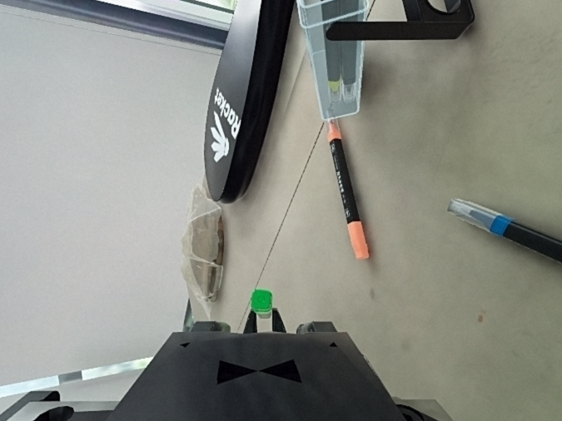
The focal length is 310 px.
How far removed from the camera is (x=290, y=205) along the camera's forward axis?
399 mm

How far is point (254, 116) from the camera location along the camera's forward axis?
1.398ft

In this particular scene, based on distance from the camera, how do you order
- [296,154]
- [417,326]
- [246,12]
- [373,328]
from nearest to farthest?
1. [417,326]
2. [373,328]
3. [296,154]
4. [246,12]

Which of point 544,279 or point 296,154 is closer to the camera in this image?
point 544,279

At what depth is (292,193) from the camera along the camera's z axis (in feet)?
1.29

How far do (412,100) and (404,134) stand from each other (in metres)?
0.03

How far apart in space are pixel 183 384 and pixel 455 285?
0.21 meters

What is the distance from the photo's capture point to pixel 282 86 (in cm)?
41.9

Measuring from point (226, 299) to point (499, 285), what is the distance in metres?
0.53

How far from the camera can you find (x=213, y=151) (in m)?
0.55

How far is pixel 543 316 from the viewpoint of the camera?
16.7 centimetres

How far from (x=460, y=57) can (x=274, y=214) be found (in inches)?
11.14

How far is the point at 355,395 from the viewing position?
40mm

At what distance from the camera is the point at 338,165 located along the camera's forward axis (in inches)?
11.63

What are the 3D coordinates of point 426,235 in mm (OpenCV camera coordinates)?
(105, 18, 227)

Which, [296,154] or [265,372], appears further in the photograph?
[296,154]

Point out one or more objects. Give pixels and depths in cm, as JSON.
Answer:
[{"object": "black racket bag", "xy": [230, 146], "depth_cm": 46.4}, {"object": "blue-capped pen", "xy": [550, 249], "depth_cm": 15.5}, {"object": "brown package", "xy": [201, 258], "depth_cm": 61.1}, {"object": "orange-capped pen", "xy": [355, 235], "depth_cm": 27.4}]

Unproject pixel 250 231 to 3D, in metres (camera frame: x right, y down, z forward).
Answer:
(-0.053, 0.036, 0.517)
